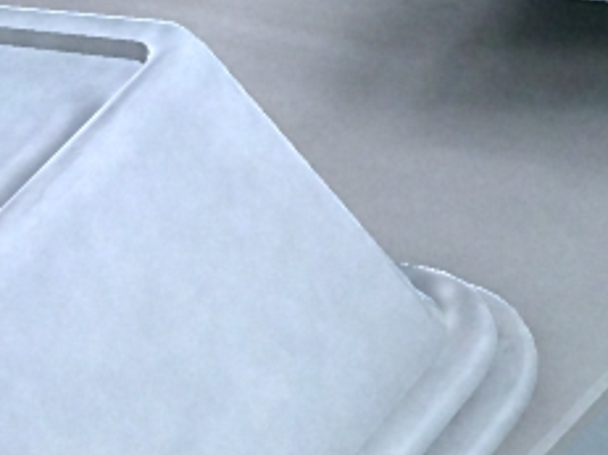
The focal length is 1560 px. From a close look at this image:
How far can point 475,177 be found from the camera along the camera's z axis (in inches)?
11.21

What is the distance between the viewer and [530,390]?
238 mm

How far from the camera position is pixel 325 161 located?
302mm

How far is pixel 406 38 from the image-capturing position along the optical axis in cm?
32.9

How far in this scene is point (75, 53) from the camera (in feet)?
0.773

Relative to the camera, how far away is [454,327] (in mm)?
240

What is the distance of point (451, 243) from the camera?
27.2 centimetres

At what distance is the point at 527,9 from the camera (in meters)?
0.325

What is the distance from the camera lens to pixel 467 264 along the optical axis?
266mm
